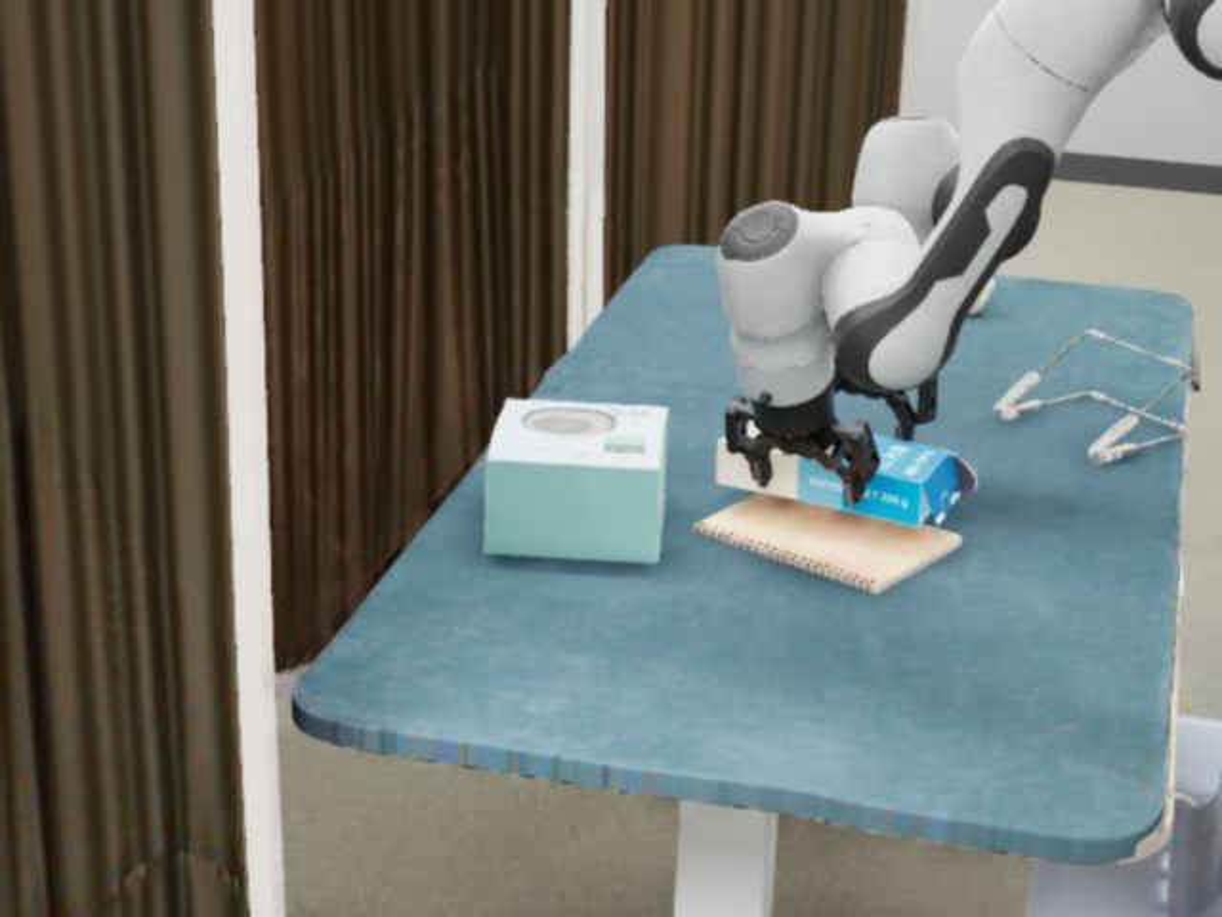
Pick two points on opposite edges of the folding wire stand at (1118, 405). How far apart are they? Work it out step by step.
True span ~ 18.5 cm
Endpoints: (1029, 372), (1189, 431)
Apparent span = sqrt((1189 - 1029)**2 + (431 - 372)**2) = 171 px
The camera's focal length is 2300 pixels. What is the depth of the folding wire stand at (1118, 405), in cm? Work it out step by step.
Distance = focal length * true span / apparent span = 2300 * 18.5 / 171 = 248.8 cm
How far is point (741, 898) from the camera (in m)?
2.002
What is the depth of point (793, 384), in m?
2.037
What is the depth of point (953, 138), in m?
2.239
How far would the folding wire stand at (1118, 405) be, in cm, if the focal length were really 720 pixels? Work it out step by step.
Distance = focal length * true span / apparent span = 720 * 18.5 / 171 = 77.9 cm
